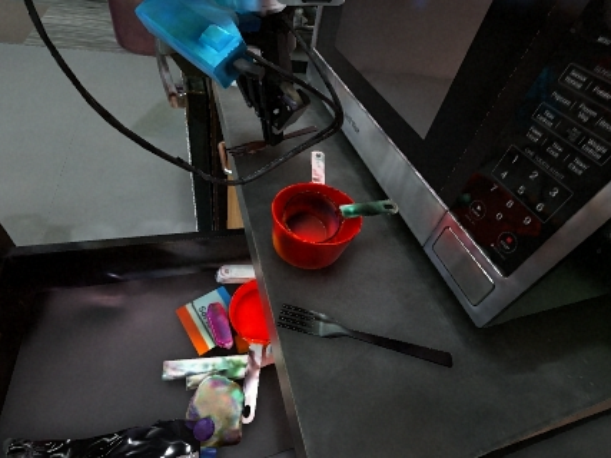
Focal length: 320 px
How far does the pearly rounded block at [222, 401] lie from the point of view of this shot? Report lengths in m. A rough figure will do. -> 0.32 m
For this image, determine the depth of the purple clip at [222, 337]. Report lengths in m. A rough figure will do. -> 0.37 m
What's the distance to the small red measuring cup at [308, 225] from the camera position? Report lengths in m. A rough figure will do. -> 0.34 m
Which is further off, the spot at [358, 425] or the spot at [173, 122]? -> the spot at [173, 122]
Please estimate how far the pearly rounded block at [222, 401] lies from the spot at [418, 362]. Report lengths in m. A rough figure will do. -> 0.19 m
Please determine how far apart the small red measuring cup at [308, 225] and the purple clip at [222, 337] are. Report lengths in m. A rough figure will do. -> 0.16 m
Compare the depth of the spot at [418, 362] and the spot at [77, 248]; which is closer to the camera? -> the spot at [418, 362]
how far the spot at [173, 122] from the spot at [193, 120]
Report lengths in m. A rough figure will do. -> 1.49 m
